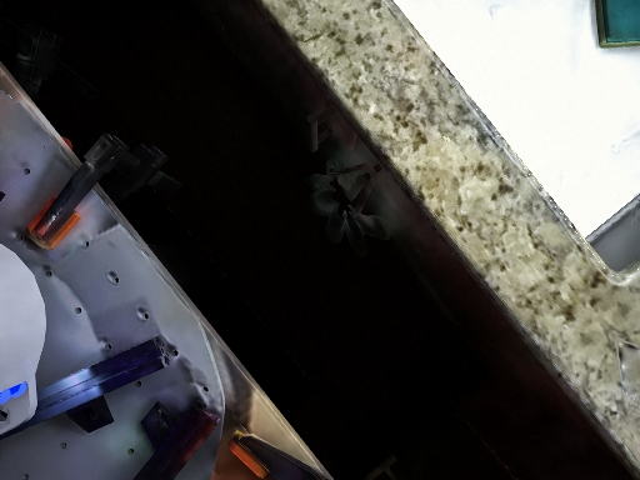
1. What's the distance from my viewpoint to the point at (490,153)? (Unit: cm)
It's 49.6 centimetres away.
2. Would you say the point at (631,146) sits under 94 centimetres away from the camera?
yep
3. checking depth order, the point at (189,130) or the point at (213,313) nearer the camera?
The point at (213,313) is closest.
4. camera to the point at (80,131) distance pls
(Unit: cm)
Maybe 136.1 centimetres.
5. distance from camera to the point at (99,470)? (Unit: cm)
Around 49.6 centimetres.
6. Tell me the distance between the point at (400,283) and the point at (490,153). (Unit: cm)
Straight line: 87.9 centimetres.
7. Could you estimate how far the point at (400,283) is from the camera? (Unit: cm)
135.6 centimetres, roughly.
